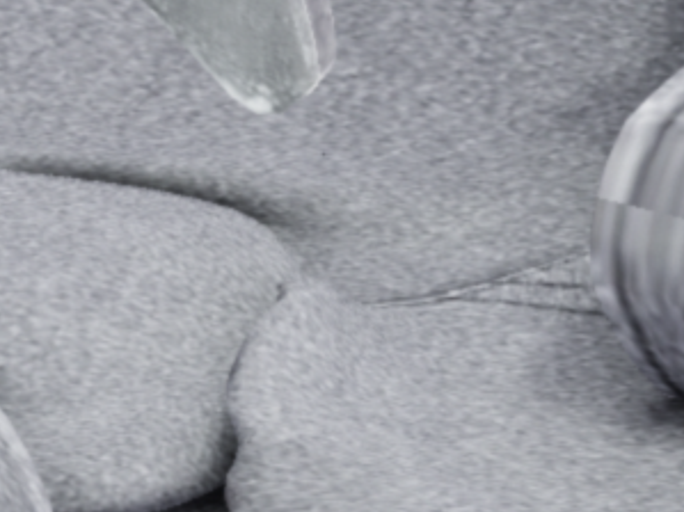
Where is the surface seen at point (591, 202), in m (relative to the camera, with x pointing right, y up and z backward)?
(0.034, 0.007, -0.647)

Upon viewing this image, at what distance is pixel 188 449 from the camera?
58.0cm

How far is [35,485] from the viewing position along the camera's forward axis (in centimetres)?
56.5

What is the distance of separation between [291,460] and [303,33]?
0.305 feet

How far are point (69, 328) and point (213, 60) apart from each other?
0.092 meters

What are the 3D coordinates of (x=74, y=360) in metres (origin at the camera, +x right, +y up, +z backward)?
(-0.033, -0.013, -0.588)

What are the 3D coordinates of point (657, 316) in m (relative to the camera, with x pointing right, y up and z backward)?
(0.040, -0.008, -0.597)

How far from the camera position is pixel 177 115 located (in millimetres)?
649

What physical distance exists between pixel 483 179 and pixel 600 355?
1.52 inches

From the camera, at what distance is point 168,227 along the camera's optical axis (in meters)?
0.607

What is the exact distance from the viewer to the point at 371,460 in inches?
22.85

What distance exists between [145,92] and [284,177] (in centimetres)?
3.0

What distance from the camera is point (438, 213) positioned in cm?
63.8

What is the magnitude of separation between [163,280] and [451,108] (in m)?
0.076

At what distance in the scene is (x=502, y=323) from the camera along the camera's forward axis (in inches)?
24.46

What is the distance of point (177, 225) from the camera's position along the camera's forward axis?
60.8 cm

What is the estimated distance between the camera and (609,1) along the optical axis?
0.690 meters
